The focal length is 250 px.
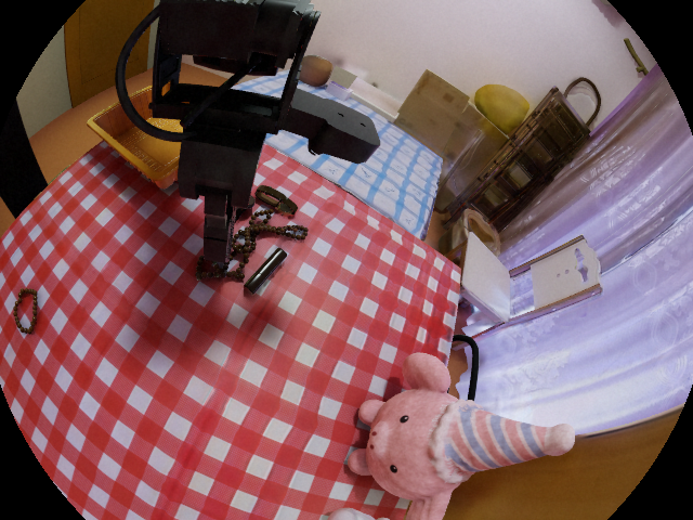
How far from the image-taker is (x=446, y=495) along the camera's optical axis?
0.534 feet

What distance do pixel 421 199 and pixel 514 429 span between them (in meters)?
0.992

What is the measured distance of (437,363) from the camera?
254 mm

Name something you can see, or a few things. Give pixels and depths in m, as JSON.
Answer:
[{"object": "brown bead necklace", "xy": [247, 250], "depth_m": 0.297}, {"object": "pink plush toy", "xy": [428, 456], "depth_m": 0.174}, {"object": "white chair", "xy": [479, 288], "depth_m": 1.012}, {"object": "dark brown looped band", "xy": [289, 206], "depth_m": 0.374}]

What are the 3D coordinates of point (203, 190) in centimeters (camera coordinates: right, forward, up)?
(-10.8, 16.4, 5.2)

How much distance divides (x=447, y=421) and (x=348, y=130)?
10.23 inches

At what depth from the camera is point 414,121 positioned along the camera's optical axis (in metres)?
1.482

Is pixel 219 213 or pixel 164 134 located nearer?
pixel 164 134

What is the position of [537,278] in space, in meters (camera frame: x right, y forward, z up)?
(0.964, 1.025, -0.096)

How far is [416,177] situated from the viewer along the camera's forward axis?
112.3 centimetres

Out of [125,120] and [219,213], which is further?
[125,120]

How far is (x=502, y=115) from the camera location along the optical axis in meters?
1.253

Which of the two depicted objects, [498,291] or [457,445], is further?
[498,291]

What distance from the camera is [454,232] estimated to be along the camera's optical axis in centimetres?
163.0

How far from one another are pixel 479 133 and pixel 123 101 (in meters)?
1.806

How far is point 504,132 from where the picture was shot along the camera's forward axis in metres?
1.369

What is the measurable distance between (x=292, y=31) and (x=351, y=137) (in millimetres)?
83

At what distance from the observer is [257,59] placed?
140 mm
